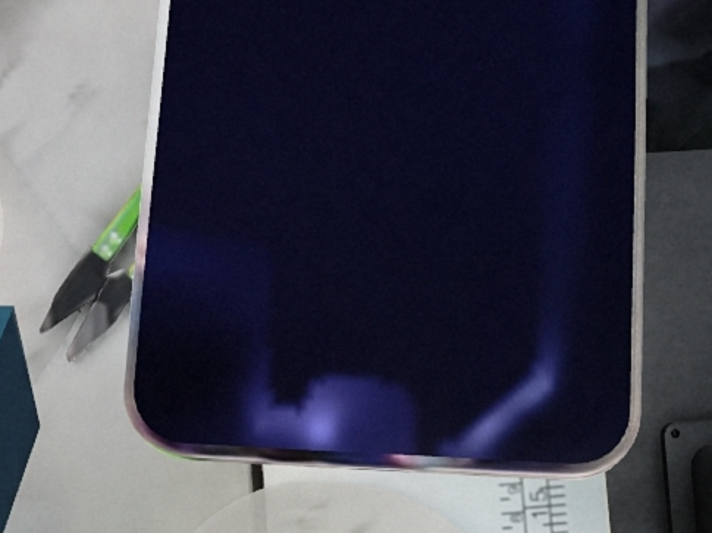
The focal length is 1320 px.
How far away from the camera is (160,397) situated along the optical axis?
0.639 ft

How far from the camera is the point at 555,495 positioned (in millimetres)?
458

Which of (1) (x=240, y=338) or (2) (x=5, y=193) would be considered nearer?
(1) (x=240, y=338)

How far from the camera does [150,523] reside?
45.2 cm

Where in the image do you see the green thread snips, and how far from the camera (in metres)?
[96, 322], 0.456 metres

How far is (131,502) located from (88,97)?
141mm

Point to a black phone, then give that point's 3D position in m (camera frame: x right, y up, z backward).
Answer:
(410,225), at (0.008, 0.006, -0.200)

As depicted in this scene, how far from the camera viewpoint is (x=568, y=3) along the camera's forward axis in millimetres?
207

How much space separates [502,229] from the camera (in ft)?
0.65

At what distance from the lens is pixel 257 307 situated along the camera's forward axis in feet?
0.65

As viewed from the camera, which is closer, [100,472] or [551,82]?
[551,82]

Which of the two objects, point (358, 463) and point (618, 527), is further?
point (618, 527)

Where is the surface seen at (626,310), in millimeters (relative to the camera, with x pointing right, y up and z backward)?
(40, -7, -195)

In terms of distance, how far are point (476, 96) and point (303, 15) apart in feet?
0.10

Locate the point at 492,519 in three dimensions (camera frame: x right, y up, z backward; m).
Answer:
(0.048, -0.088, -0.456)

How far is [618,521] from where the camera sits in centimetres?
93.2

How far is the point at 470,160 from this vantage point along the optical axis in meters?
0.20

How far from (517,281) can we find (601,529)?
0.924 feet
